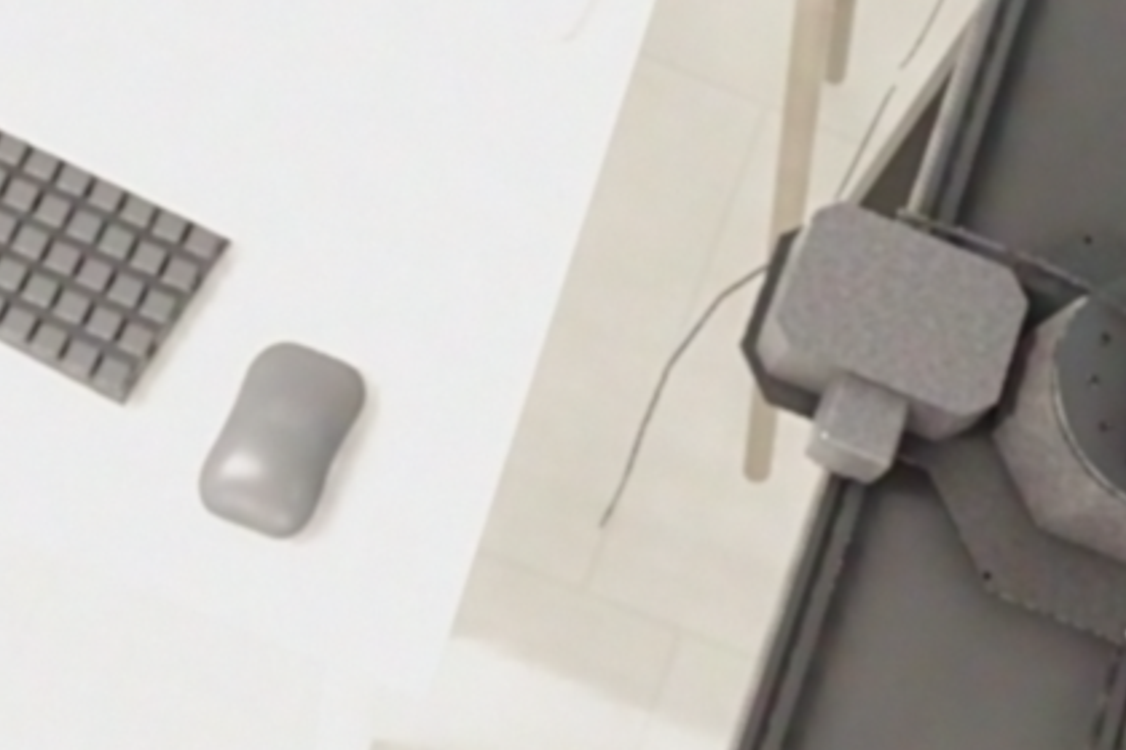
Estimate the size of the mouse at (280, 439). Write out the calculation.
Real span ≈ 9.6 cm
Edge pixels: (241, 527), (321, 351)
Span in the image = √((321 - 241)² + (527 - 351)²) = 193 px
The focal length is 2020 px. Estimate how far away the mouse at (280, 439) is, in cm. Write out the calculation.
Depth = focal length · real span / span in the image = 2020 · 9.6 / 193 = 100.5 cm
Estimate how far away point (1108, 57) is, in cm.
113.2
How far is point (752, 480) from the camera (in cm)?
177.4
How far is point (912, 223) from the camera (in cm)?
104.3
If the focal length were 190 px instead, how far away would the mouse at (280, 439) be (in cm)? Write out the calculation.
Depth = focal length · real span / span in the image = 190 · 9.6 / 193 = 9.5 cm
